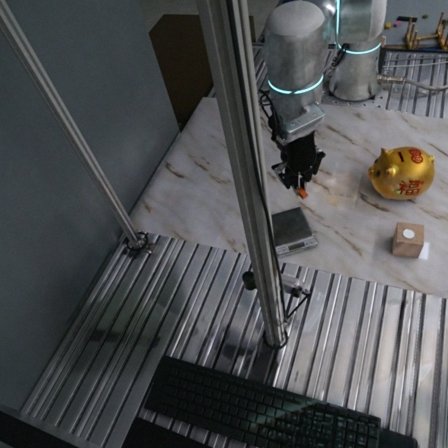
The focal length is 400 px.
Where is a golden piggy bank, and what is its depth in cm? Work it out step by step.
Pixel: (388, 175)
Edge pixels: (401, 147), (401, 199)
Span in pixels = 199 - 147 = 52 px
True span ≈ 13.2 cm
Depth = focal length * true span / span in pixels = 400 * 13.2 / 52 = 101.5 cm
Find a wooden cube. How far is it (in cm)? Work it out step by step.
Pixel: (409, 245)
Edge pixels: (406, 256), (410, 223)
Span in pixels = sqrt((410 - 406)^2 + (256 - 223)^2) = 33 px
True span ≈ 8.1 cm
Depth = focal length * true span / span in pixels = 400 * 8.1 / 33 = 98.2 cm
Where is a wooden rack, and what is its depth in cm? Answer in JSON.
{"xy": [410, 38], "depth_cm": 158.0}
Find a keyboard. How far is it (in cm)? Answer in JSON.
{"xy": [304, 420], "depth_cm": 76.4}
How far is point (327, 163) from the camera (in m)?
1.175
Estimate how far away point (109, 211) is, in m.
1.090
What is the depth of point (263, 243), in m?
0.542
